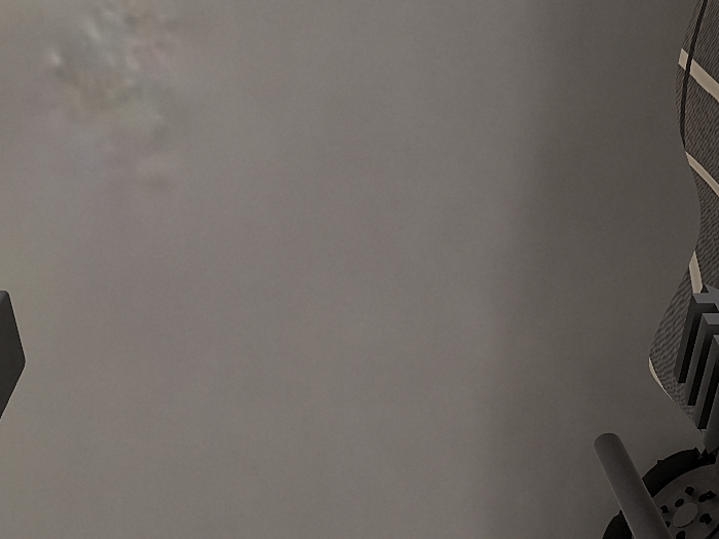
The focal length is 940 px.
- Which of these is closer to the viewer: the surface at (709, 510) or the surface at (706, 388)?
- the surface at (706, 388)
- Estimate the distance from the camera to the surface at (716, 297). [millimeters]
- 109mm
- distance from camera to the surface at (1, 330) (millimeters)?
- 109mm
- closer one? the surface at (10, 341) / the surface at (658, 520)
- the surface at (10, 341)
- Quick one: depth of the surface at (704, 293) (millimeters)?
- 110mm
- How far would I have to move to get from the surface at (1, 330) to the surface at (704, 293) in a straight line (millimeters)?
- 81mm
